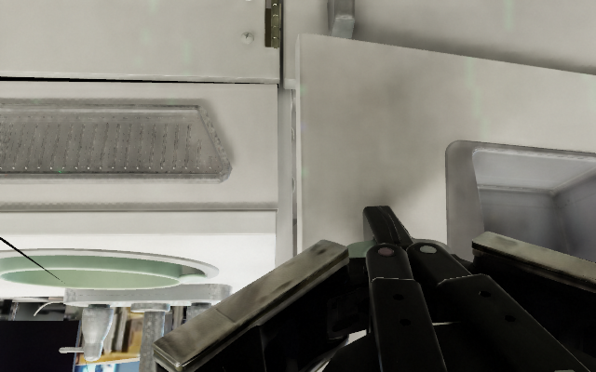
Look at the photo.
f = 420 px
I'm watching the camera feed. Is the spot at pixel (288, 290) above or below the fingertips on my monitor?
below
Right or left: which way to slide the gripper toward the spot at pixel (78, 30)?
left
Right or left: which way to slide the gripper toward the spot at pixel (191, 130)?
left
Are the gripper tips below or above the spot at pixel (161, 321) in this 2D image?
above
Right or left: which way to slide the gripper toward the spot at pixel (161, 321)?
left
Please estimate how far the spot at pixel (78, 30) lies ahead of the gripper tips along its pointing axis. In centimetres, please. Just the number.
10.8
